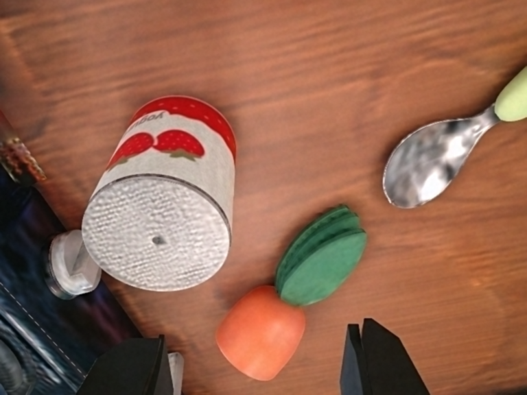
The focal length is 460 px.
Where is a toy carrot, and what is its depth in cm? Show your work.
Location: (322, 252)
Edges: (234, 365), (358, 216)
Size in pixels = sqrt((358 - 234)**2 + (365 - 216)**2) = 194 px
Real size ~ 9.0 cm
Distance = focal length * real size / size in pixels = 460 * 9.0 / 194 = 21.3 cm
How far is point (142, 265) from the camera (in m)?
0.144
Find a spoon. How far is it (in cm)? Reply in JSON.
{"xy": [444, 144], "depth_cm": 18.9}
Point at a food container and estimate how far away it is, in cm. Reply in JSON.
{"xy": [139, 212], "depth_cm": 13.3}
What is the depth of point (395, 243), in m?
0.221
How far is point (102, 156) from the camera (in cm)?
19.1
